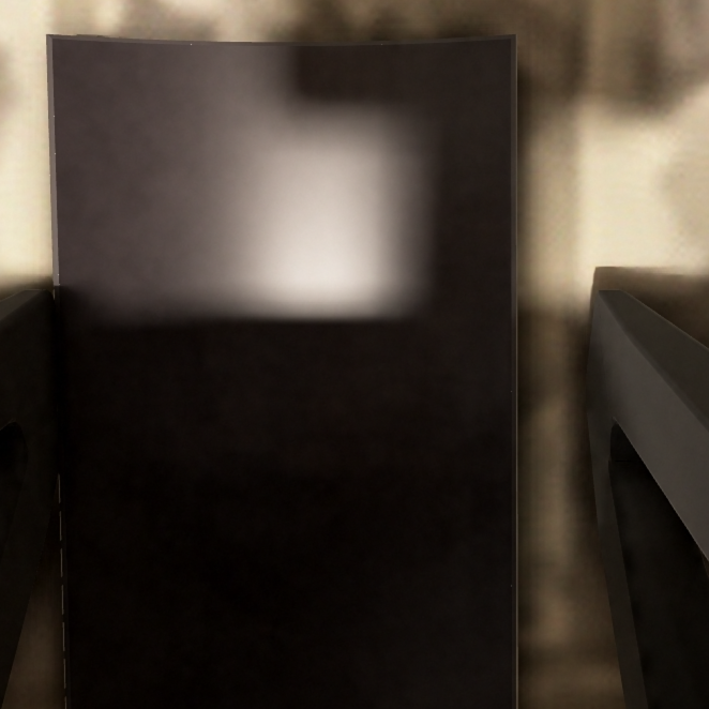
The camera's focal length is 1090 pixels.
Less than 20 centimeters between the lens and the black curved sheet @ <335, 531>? yes
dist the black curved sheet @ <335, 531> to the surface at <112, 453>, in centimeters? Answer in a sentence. A string stretched from the black curved sheet @ <335, 531> to the surface at <112, 453> would measure 2.6 centimeters.
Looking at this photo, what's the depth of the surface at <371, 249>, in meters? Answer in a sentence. From the viewpoint of this photo, the surface at <371, 249> is 0.119 meters away.
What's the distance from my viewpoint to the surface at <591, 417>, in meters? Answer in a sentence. The range from the camera to the surface at <591, 417> is 0.115 meters.
